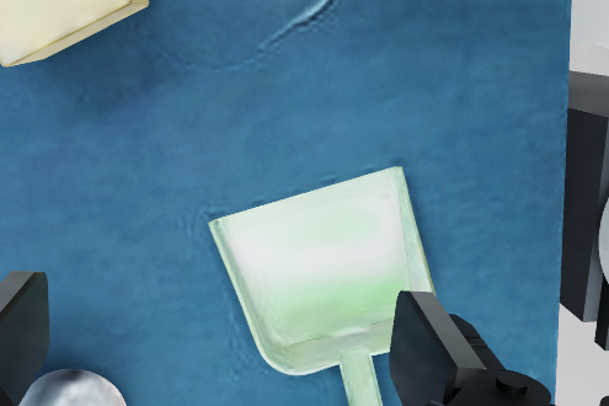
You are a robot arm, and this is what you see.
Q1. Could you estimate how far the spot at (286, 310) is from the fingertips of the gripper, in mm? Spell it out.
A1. Two hundred eighty-two millimetres.

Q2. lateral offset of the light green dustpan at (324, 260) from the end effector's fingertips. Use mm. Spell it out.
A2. Fifty-eight millimetres to the right.

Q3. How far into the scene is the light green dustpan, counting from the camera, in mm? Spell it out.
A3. Four hundred twenty-two millimetres.

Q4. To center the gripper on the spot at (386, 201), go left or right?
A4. Right.

